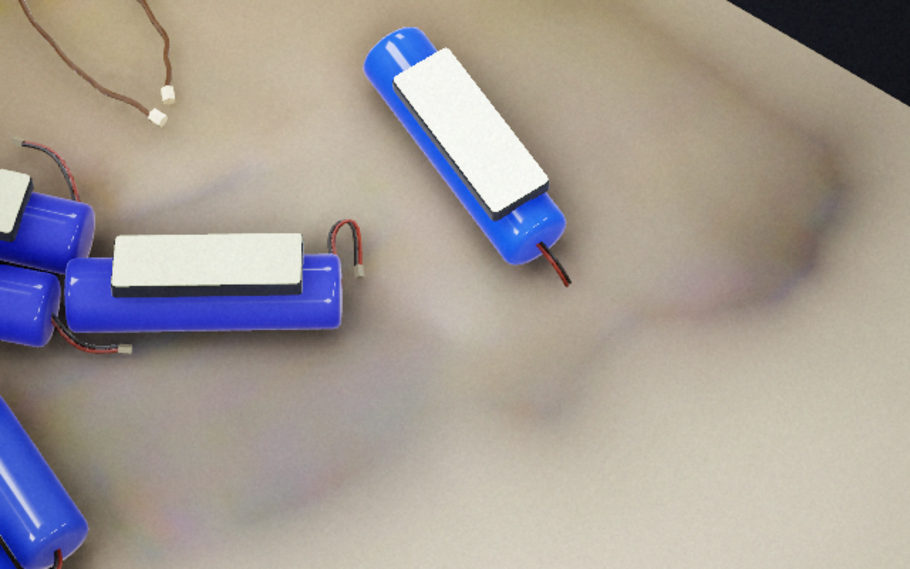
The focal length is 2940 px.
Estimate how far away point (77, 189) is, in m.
0.704
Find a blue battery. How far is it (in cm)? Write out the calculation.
Position in the image: (93, 289)
Edge pixels: (65, 313), (363, 270)
Span in pixels = sqrt((363 - 65)^2 + (313 - 270)^2) = 301 px
True span ≈ 7.2 cm
Distance = focal length * true span / span in pixels = 2940 * 7.2 / 301 = 70.3 cm
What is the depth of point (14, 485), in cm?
65.5
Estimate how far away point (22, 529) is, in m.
0.652
